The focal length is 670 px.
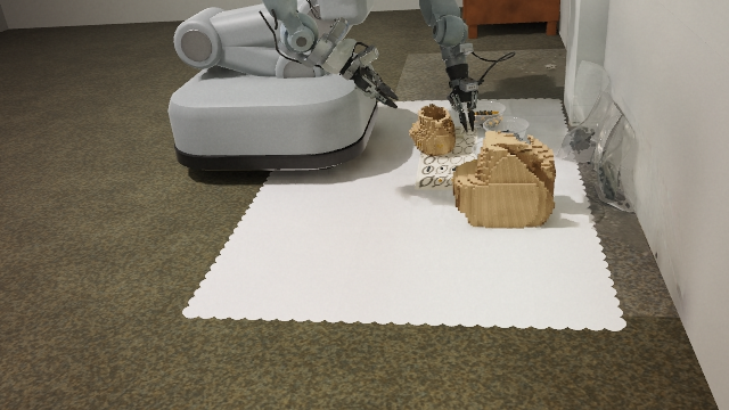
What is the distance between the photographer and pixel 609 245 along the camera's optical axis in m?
1.579

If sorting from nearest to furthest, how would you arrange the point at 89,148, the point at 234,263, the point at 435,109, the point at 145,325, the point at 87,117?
1. the point at 145,325
2. the point at 234,263
3. the point at 435,109
4. the point at 89,148
5. the point at 87,117

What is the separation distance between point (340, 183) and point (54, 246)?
80.0 centimetres

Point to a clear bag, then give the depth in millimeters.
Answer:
(581, 141), 1955 millimeters

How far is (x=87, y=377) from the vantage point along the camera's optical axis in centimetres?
130.9

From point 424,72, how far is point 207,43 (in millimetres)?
1150

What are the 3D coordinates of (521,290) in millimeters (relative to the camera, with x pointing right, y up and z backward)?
(338, -186, -1447)

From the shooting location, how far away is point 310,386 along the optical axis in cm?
123.7

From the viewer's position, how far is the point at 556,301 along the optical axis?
1406 mm

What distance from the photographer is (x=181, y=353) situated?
4.431ft

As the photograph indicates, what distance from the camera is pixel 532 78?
2.726m

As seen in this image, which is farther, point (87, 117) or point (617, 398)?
point (87, 117)

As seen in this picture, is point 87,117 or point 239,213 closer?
point 239,213

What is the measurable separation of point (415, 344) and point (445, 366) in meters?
0.086

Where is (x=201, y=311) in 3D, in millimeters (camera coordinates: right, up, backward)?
(-359, -234, -1473)

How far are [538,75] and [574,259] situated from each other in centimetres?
139.2

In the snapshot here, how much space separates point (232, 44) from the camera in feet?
6.688

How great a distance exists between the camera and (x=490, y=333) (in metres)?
1.331
